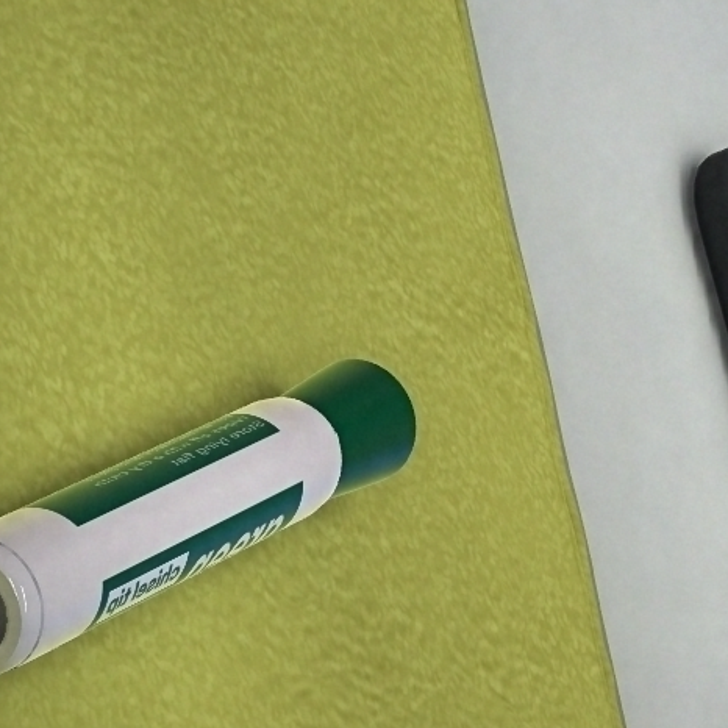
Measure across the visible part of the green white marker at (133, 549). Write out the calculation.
True span ≈ 1.8 cm
Endpoints: (95, 473), (156, 595)
Apparent span = √((156 − 95)² + (595 − 473)²) = 136 px
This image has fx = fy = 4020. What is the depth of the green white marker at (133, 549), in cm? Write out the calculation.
Distance = focal length × true span ÷ apparent span = 4020 × 1.8 ÷ 136 = 53.2 cm
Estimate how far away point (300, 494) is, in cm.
58.0
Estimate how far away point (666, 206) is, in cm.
76.8
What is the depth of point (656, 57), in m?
0.786
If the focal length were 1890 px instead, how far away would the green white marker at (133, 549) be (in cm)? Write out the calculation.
Distance = focal length × true span ÷ apparent span = 1890 × 1.8 ÷ 136 = 25.0 cm
